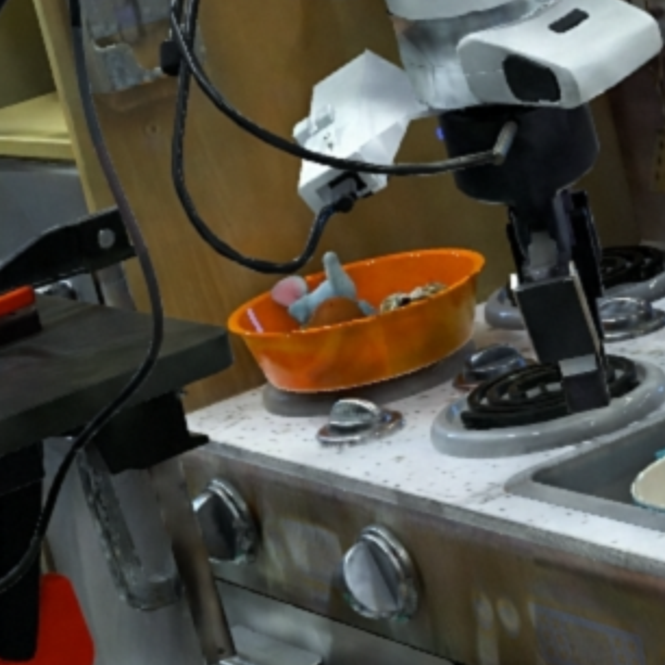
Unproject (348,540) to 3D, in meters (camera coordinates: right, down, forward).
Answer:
(0.009, 0.116, 1.631)

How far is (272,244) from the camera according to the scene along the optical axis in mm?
1840

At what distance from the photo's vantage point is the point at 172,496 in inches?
60.26

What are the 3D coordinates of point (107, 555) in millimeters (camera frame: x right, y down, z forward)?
(-143, 142, 1864)

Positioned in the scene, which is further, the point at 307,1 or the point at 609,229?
the point at 609,229

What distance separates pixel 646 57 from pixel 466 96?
0.088 metres

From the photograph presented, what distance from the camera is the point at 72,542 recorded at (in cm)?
202.8

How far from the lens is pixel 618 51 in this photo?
1345 millimetres

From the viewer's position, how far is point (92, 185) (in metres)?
1.778

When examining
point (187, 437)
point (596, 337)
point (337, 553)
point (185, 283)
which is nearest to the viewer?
point (596, 337)

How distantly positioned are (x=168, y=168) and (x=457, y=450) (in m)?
0.324

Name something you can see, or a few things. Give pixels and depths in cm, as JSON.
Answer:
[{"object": "orange bowl", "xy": [264, 329], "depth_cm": 179.3}, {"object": "hanging spatula", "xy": [663, 142], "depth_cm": 180.3}]

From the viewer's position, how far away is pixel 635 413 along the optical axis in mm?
1564

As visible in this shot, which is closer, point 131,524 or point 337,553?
point 337,553

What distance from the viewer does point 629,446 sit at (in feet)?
5.047

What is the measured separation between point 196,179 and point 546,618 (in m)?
0.465

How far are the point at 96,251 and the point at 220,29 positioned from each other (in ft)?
1.166

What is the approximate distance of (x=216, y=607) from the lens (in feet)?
5.079
